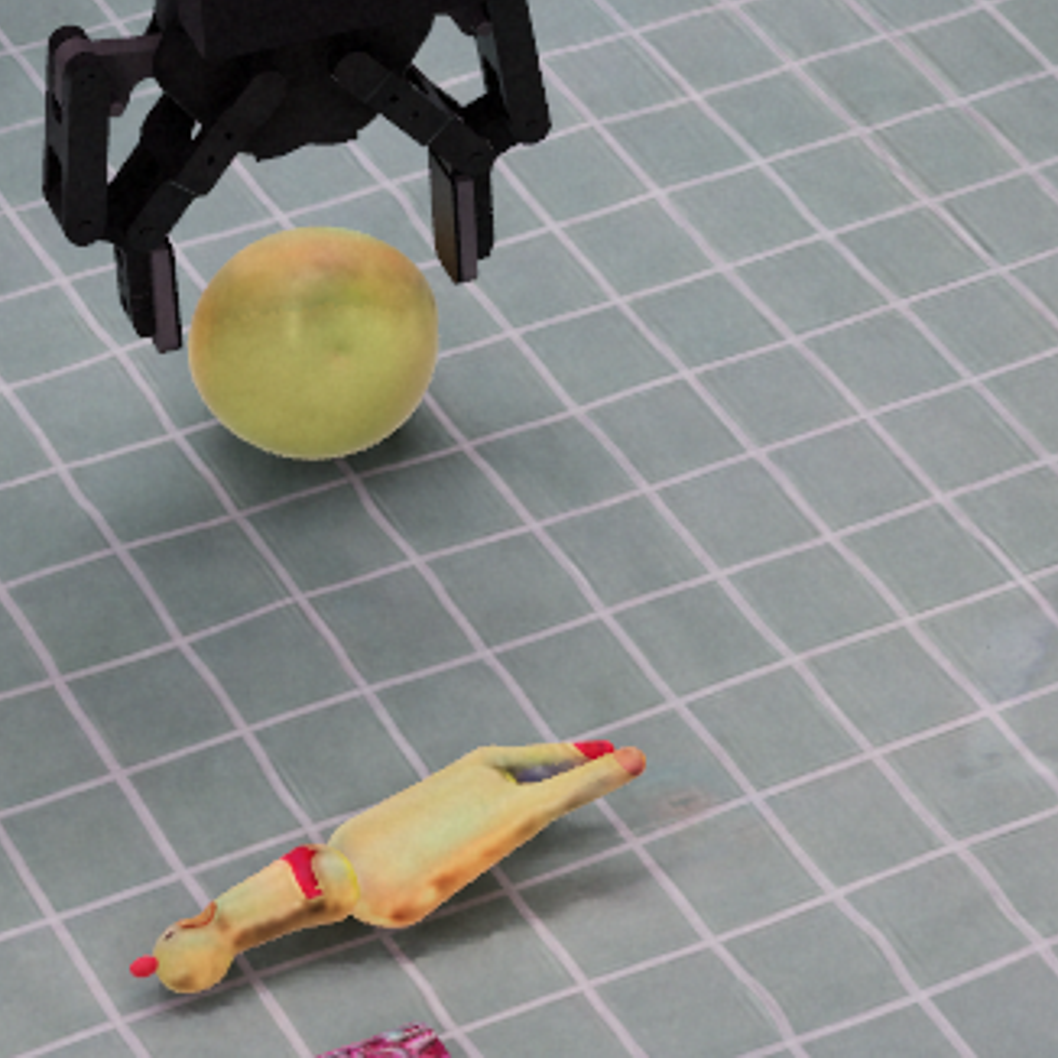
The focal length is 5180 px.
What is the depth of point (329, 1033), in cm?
137.6
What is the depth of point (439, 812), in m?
1.40
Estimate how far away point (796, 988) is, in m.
1.39
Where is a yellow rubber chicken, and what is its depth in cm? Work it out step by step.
Location: (358, 864)
Opposite edges: (169, 988), (613, 743)
Size in pixels = √((613 - 169)² + (988 - 743)²) = 507 px
Actual size ≈ 14.2 cm
Distance from the camera = focal length · actual size / size in pixels = 5180 · 14.2 / 507 = 145.1 cm
